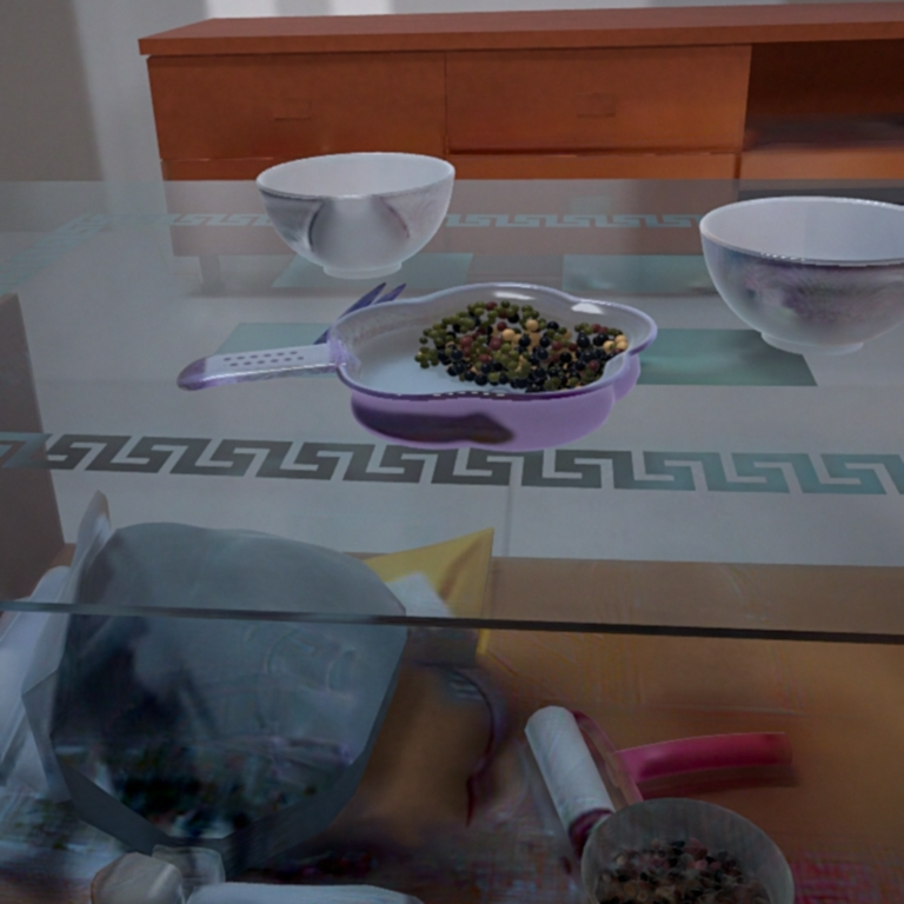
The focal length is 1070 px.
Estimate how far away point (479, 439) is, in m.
0.429
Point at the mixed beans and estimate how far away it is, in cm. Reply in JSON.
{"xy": [522, 373], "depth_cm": 47.9}
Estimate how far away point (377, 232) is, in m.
0.616
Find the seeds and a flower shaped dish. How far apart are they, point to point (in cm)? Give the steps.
Seeds: pixel (670, 881), depth ≈ 62.0 cm
Flower shaped dish: pixel (430, 398), depth ≈ 41.6 cm
Difference in the image plane ≈ 30.1 cm
Depth difference = 62.0 − 41.6 = 20.4 cm
Distance = √(difference in the image plane² + depth difference²) = √(30.1² + 20.4²) = 36.4 cm
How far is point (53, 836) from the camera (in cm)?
69.1
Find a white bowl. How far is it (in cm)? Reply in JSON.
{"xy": [852, 292], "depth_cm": 47.8}
